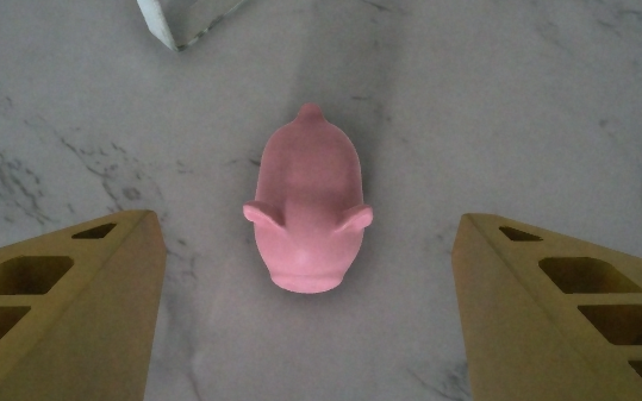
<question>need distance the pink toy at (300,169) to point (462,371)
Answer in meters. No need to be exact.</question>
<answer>0.07</answer>
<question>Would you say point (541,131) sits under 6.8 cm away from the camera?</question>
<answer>Nope</answer>
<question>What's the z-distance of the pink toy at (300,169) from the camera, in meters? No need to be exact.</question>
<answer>0.13</answer>
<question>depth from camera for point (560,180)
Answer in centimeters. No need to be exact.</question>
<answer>16</answer>
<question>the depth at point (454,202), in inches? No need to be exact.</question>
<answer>6</answer>
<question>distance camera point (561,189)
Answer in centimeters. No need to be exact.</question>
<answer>16</answer>
